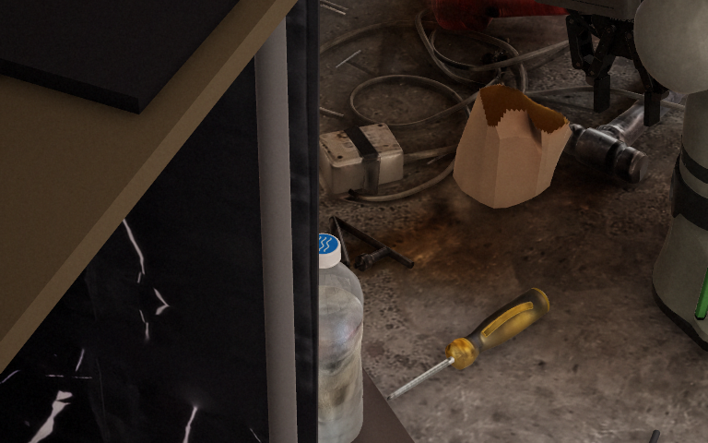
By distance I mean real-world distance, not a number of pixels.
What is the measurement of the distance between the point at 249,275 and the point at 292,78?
7.47 inches

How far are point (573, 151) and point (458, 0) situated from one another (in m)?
0.252

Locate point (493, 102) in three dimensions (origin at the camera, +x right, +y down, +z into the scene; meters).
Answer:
(0.144, -0.122, 2.727)

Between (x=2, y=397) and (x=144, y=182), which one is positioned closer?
(x=144, y=182)

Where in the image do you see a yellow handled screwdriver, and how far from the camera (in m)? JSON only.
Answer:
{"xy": [505, 326], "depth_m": 2.538}

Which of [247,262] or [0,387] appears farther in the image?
[0,387]

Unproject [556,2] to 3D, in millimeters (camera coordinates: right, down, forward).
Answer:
(204, -221, 2661)

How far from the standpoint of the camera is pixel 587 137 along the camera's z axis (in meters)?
2.745

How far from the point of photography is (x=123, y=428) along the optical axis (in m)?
2.042

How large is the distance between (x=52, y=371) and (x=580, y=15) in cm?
92.1

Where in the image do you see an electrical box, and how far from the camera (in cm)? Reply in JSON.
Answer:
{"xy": [364, 157], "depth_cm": 272.0}

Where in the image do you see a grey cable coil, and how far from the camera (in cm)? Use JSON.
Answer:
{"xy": [460, 101], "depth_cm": 284.5}

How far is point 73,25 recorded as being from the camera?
5.156ft

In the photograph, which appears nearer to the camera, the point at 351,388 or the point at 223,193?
the point at 223,193

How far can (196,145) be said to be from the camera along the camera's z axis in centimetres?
182.2

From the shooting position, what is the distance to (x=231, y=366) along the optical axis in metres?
1.944

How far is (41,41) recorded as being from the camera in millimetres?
1560

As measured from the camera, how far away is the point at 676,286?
100.28 inches

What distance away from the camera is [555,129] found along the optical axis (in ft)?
8.924

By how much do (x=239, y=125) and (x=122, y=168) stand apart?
0.312 m

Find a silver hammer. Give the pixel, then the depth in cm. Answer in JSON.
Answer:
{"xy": [599, 153], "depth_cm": 273.4}
